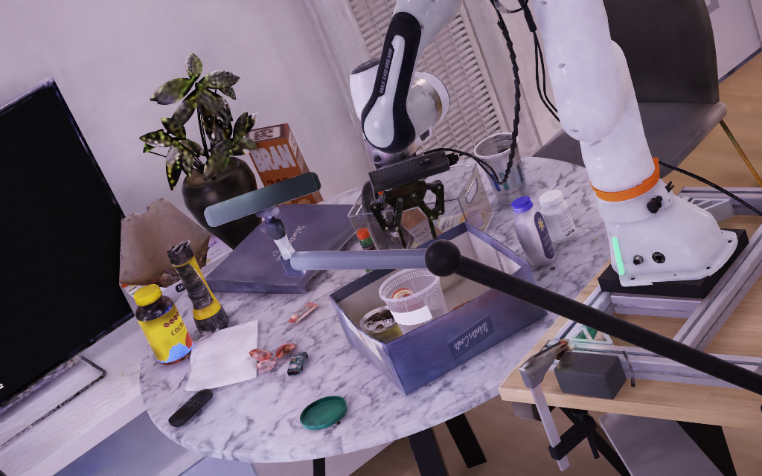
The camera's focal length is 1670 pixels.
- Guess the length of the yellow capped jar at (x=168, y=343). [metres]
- 0.14 metres
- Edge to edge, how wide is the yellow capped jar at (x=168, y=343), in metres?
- 0.08 metres
